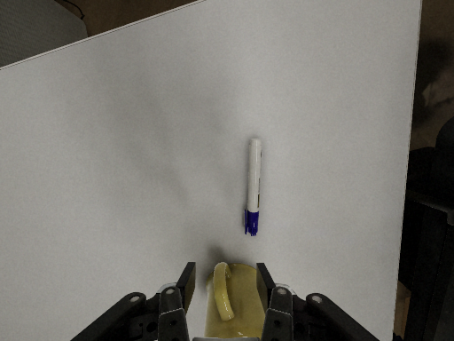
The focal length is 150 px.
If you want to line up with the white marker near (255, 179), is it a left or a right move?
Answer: Right.
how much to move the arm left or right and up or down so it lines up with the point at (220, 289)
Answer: Left by 0.3 in, down by 1.7 in.
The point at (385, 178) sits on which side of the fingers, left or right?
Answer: Right.
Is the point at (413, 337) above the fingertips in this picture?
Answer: No.
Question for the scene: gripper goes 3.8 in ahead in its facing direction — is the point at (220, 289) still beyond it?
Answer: No.
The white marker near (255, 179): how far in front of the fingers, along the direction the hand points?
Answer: About 1.5 in.
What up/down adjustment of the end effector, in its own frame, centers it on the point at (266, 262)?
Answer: Down by 1.7 in.
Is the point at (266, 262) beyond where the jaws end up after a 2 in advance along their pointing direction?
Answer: Yes.
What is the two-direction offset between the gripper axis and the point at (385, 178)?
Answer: Right by 8.4 in, up by 3.5 in.
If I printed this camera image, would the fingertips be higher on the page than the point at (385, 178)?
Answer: No.
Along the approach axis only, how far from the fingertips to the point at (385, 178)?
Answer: About 2.2 in.
